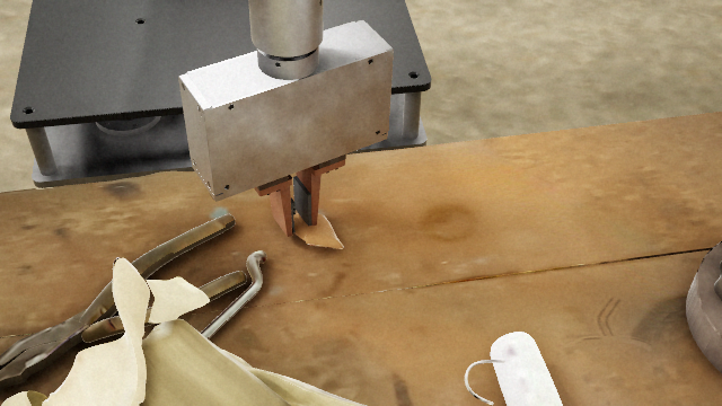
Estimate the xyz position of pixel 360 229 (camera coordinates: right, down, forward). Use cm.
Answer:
(0.0, 2.2, 71.5)

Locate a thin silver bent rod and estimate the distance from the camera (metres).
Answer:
[255,258], 0.675 metres

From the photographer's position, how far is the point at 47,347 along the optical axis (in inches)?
24.29

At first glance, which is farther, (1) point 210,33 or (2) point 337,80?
(1) point 210,33

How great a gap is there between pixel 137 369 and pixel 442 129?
3.625 ft

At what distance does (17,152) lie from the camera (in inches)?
57.97

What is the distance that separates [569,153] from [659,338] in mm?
203

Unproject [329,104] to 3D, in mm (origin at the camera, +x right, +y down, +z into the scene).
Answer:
(-22, -69, 616)

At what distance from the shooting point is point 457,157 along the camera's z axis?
777 millimetres

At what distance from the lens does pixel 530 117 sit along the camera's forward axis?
1.543m

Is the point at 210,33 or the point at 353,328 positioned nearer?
the point at 353,328

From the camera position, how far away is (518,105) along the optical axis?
156.7cm

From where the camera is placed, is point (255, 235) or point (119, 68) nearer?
point (255, 235)

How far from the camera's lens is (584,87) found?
1.604m

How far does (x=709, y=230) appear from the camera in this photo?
0.716 metres

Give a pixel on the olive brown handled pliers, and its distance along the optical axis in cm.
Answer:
[41,347], 61.7 cm

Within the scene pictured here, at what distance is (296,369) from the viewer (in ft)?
2.036

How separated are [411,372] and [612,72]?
3.816 feet

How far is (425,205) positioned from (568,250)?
12.2 centimetres
